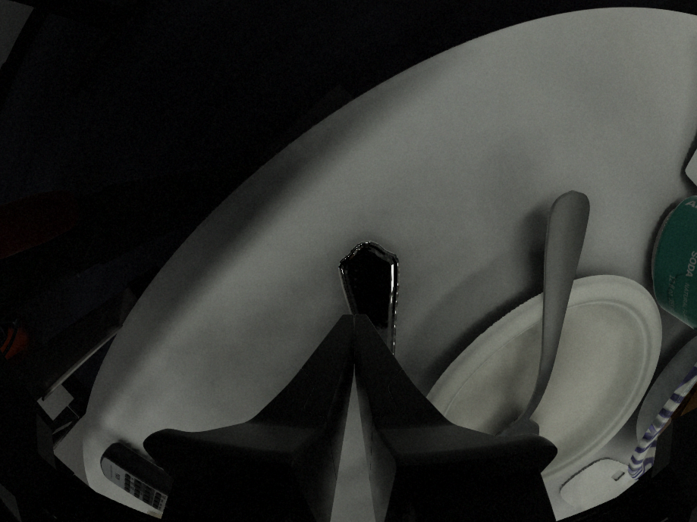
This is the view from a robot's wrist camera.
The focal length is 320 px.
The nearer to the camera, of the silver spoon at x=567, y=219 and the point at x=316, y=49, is the silver spoon at x=567, y=219.
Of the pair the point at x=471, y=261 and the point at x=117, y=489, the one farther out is the point at x=117, y=489.
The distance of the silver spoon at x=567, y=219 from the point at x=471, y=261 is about 41 mm.
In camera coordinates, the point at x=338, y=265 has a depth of 119 mm.
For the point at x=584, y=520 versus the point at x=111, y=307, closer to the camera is the point at x=584, y=520.
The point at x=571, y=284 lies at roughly 98 mm from the camera.
